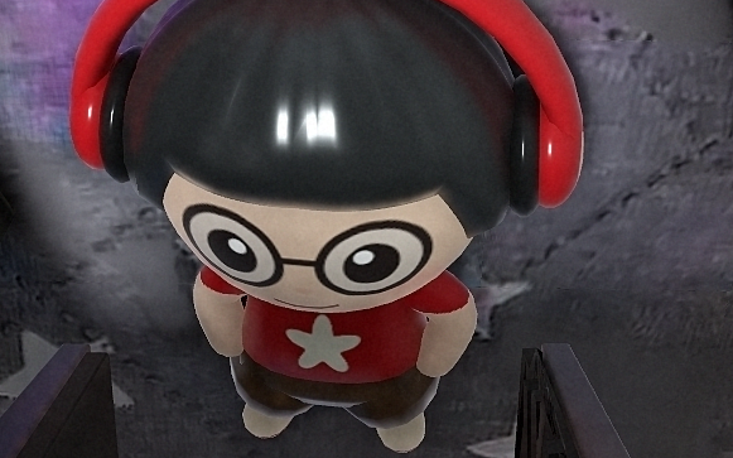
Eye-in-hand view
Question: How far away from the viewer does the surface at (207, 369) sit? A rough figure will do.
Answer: ~20 centimetres.

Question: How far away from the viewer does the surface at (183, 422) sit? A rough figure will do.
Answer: ~20 centimetres.

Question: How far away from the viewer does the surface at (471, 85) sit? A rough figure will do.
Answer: ~12 centimetres.

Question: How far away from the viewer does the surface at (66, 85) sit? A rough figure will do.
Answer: ~17 centimetres.

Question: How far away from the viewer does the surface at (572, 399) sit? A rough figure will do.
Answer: ~12 centimetres.

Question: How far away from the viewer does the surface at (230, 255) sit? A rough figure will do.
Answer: ~13 centimetres.

